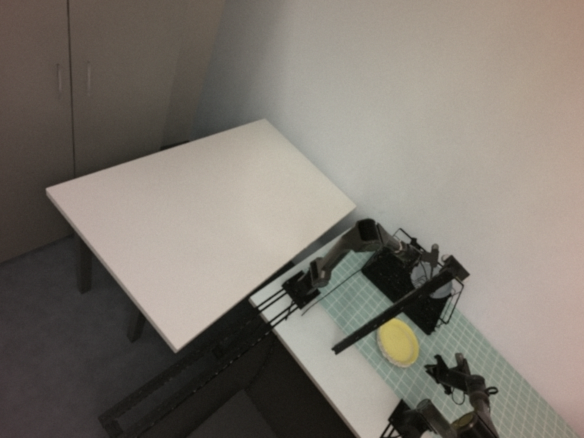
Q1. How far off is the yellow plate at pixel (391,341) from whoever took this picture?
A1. 1.45 meters.

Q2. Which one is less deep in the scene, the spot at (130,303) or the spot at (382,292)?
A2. The spot at (382,292).

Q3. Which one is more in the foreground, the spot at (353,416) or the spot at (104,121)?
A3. The spot at (353,416).

